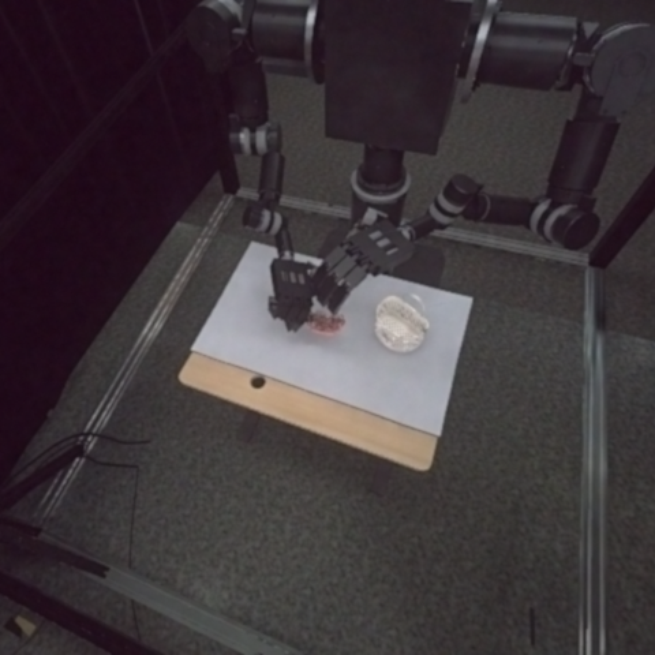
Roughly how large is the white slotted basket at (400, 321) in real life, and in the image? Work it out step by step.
True span ≈ 16.7 cm
Edge pixels: (401, 297), (401, 351)
Span in pixels = 351 - 297 = 54 px
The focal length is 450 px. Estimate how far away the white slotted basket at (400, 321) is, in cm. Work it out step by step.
Depth = focal length × true span / span in pixels = 450 × 16.7 / 54 = 139.2 cm
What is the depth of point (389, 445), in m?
1.270
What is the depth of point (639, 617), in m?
1.531
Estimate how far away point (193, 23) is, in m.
1.096
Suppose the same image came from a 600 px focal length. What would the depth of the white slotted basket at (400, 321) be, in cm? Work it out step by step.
Depth = focal length × true span / span in pixels = 600 × 16.7 / 54 = 185.6 cm
